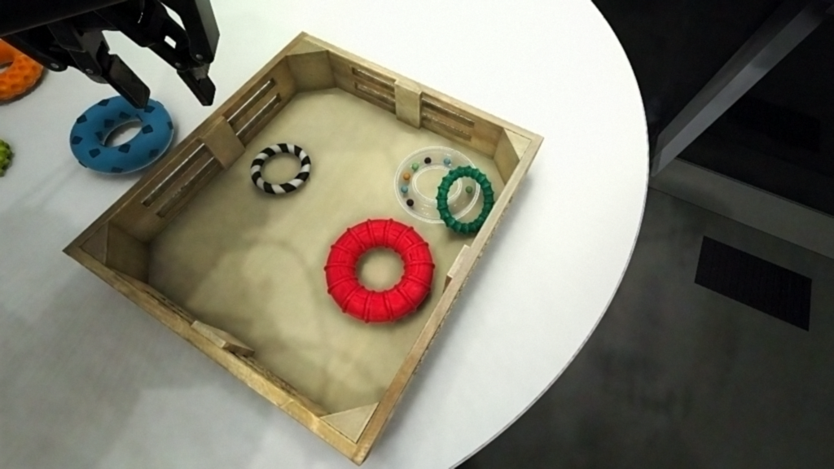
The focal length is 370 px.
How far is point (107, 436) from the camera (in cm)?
28.0
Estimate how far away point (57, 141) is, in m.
0.399
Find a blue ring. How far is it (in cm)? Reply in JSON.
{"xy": [110, 118], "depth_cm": 38.8}
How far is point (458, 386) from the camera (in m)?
0.297
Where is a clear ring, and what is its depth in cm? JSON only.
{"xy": [452, 158], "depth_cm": 36.3}
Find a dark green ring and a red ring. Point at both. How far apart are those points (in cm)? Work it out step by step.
Dark green ring: at (488, 200), depth ≈ 34.9 cm
Red ring: at (357, 244), depth ≈ 32.0 cm
Difference in the image plane ≈ 12.7 cm
Depth difference = 34.9 − 32.0 = 2.9 cm
Total distance = √(difference in the image plane² + depth difference²) = √(12.7² + 2.9²) = 13.0 cm
